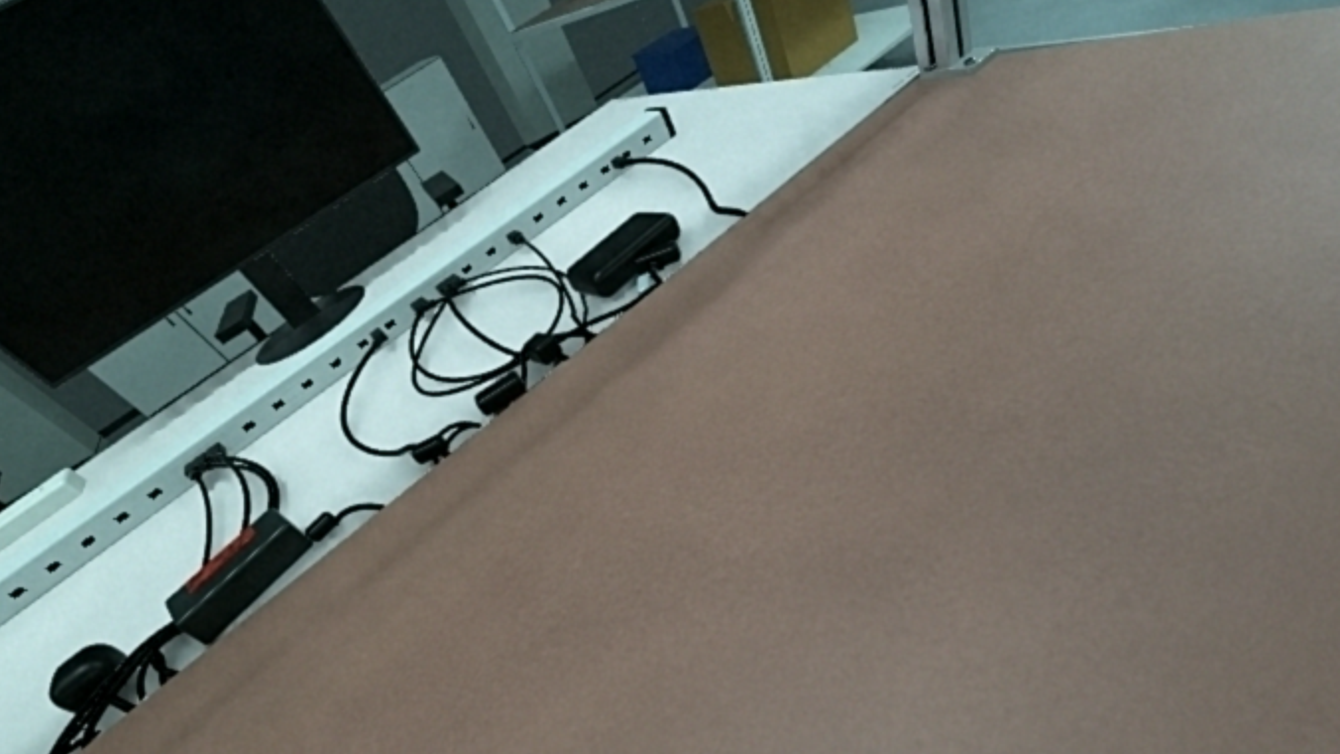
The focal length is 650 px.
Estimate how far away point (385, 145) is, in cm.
97.7
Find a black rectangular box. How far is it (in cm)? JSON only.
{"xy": [219, 590], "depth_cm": 50.2}
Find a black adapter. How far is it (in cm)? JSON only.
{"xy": [643, 241], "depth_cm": 64.8}
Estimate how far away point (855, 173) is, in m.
0.61
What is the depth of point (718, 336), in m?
0.51
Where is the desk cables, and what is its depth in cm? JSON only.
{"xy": [157, 639], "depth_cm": 51.1}
